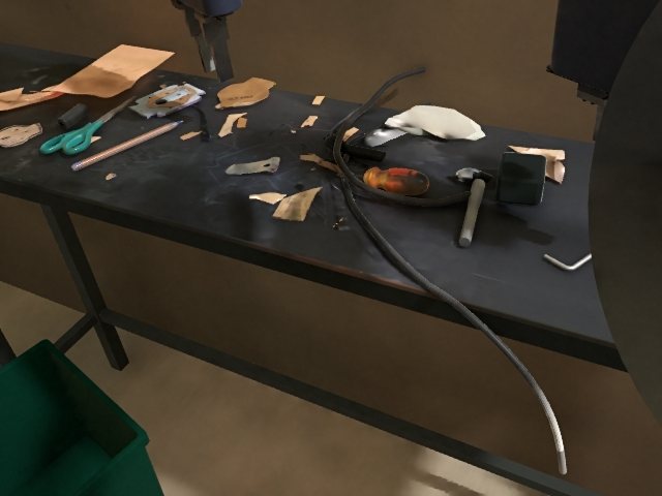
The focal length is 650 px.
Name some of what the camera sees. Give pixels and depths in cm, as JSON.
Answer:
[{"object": "thin metal plate", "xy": [257, 165], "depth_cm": 77.8}, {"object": "dark block", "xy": [520, 168], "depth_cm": 68.4}, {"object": "thin dark cable", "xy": [430, 288], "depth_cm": 59.4}, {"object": "large tan sheet", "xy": [122, 60], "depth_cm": 107.0}]

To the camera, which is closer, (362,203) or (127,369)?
(362,203)

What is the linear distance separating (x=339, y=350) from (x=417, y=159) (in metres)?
0.729

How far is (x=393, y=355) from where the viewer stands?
1.341 m

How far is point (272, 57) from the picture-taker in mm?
1029

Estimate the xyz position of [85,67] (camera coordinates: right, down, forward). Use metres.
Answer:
(-0.405, -0.297, 1.069)

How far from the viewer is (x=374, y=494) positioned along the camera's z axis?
140.1cm

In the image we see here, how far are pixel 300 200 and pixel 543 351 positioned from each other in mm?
623

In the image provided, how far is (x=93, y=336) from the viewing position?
6.025 feet

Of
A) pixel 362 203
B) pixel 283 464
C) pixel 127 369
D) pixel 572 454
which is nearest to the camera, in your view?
pixel 362 203

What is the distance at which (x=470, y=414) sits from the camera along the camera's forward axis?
1.338 metres

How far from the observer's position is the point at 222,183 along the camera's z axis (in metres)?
0.767

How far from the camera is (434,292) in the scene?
59.1 centimetres

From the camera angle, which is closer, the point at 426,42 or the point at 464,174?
the point at 464,174

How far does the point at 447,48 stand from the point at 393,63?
0.086m

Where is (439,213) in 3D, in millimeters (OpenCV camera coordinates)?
(115, -37, 690)

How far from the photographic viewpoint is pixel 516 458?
1.351 meters

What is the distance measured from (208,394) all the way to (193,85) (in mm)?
911
